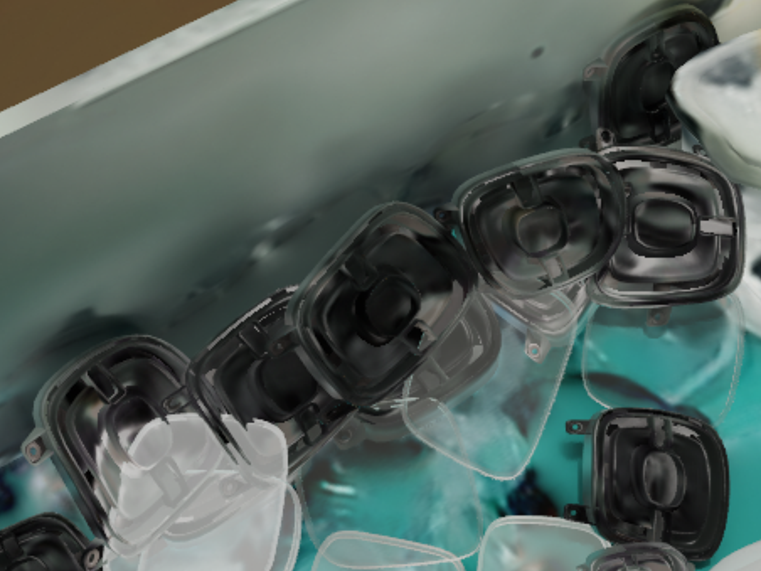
1. Ignore everything else; how wide is the housing seen at column 569, row 223?
around 5 inches
2. Tell me the distance between the camera and the housing seen at column 569, row 223.
around 38 inches
